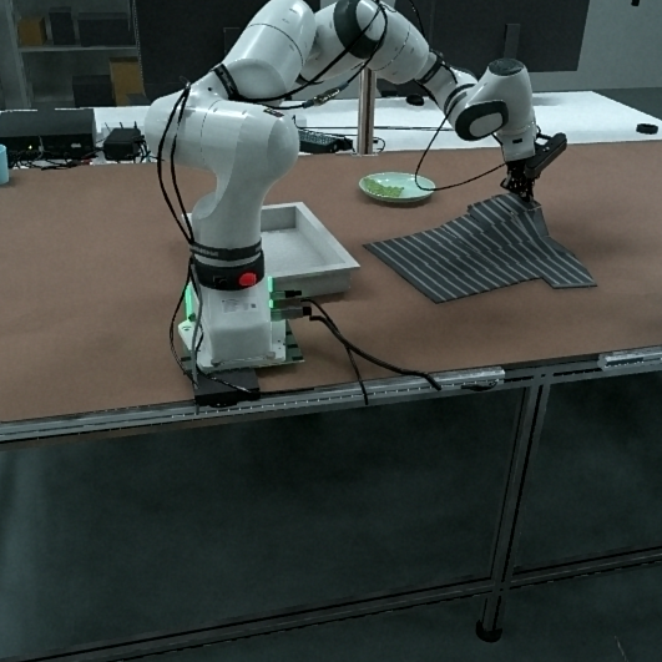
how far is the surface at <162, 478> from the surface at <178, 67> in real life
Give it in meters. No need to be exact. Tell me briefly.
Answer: I get 1.3 m.
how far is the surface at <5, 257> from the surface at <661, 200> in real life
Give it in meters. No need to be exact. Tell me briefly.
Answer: I get 1.6 m.
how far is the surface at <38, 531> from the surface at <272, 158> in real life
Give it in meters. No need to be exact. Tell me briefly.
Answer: I get 1.3 m.
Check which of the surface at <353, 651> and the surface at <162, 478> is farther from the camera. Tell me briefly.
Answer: The surface at <162, 478>.
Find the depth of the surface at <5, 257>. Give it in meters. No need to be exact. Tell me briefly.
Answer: It's 1.6 m away.
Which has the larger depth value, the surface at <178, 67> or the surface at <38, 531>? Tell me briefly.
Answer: That's the surface at <178, 67>.
